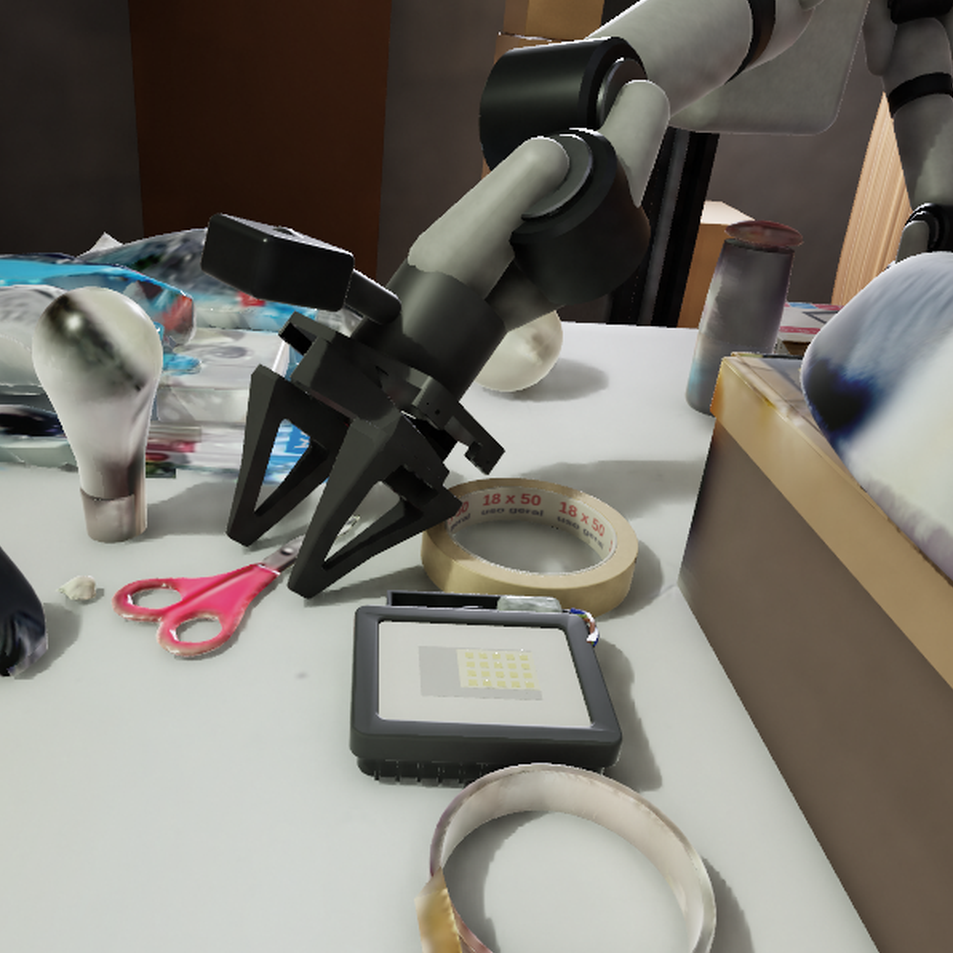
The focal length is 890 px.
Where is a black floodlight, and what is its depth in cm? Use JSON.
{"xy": [514, 693], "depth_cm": 31.0}
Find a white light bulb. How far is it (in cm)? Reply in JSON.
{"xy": [95, 374], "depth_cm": 36.1}
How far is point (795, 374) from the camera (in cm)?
34.4
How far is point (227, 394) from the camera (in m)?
0.511
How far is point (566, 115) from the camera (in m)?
0.378
